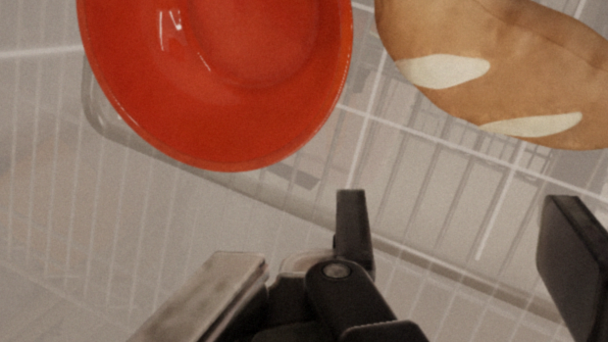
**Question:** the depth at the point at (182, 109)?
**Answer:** 39.2 cm.

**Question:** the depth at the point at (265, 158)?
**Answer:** 34.9 cm.

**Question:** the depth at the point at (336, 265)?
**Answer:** 12.2 cm.

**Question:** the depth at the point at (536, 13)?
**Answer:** 29.6 cm.

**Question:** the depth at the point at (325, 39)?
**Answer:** 36.0 cm.

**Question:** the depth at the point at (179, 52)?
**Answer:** 39.9 cm.

